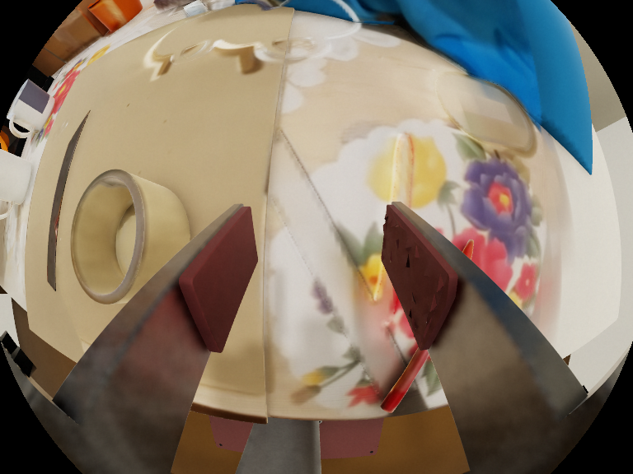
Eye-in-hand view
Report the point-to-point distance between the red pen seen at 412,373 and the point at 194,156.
About 23.6 cm
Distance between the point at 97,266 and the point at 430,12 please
About 40.9 cm
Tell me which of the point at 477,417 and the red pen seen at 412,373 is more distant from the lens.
The red pen seen at 412,373
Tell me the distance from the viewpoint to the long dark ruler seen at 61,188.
About 15.2 cm
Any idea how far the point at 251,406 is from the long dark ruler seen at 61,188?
About 32.9 cm
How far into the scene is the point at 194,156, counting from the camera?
About 15.8 cm
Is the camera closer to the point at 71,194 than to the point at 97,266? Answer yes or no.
No
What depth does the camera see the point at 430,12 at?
About 14.6 cm
